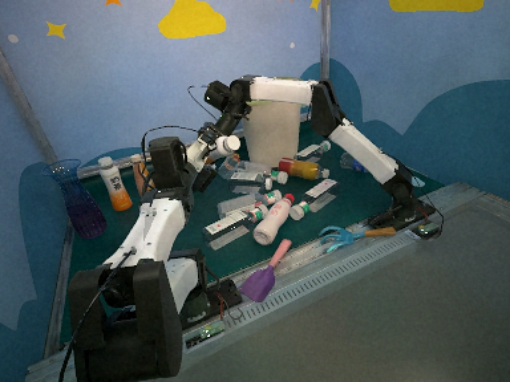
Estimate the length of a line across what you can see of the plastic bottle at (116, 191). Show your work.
Physical span ≈ 16.3 cm
Opposite edges: (107, 165), (124, 210)
Span in the image = sqrt((124 - 107)^2 + (210 - 165)^2) = 48 px
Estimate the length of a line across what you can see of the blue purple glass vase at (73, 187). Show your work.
Physical span ≈ 23.3 cm
Opposite edges: (57, 161), (101, 233)
Span in the image = sqrt((101 - 57)^2 + (233 - 161)^2) = 84 px
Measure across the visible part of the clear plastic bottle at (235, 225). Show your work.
Physical span ≈ 18.7 cm
Opposite edges: (203, 242), (262, 212)
Span in the image = sqrt((262 - 203)^2 + (242 - 212)^2) = 66 px
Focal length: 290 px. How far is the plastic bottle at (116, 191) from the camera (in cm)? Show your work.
Distance from the camera = focal length * physical span / span in the image = 290 * 16.3 / 48 = 98.5 cm
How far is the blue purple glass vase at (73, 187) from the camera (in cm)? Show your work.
Distance from the camera = focal length * physical span / span in the image = 290 * 23.3 / 84 = 80.4 cm
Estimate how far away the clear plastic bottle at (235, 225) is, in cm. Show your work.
Distance from the camera = focal length * physical span / span in the image = 290 * 18.7 / 66 = 82.2 cm
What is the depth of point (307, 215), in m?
0.870
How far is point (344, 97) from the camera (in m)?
1.345
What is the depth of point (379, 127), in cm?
121.2
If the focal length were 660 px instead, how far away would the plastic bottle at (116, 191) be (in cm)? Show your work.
Distance from the camera = focal length * physical span / span in the image = 660 * 16.3 / 48 = 224.1 cm
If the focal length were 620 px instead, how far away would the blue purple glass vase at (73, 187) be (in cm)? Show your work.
Distance from the camera = focal length * physical span / span in the image = 620 * 23.3 / 84 = 172.0 cm
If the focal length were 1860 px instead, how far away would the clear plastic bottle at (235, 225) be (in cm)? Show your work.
Distance from the camera = focal length * physical span / span in the image = 1860 * 18.7 / 66 = 527.0 cm
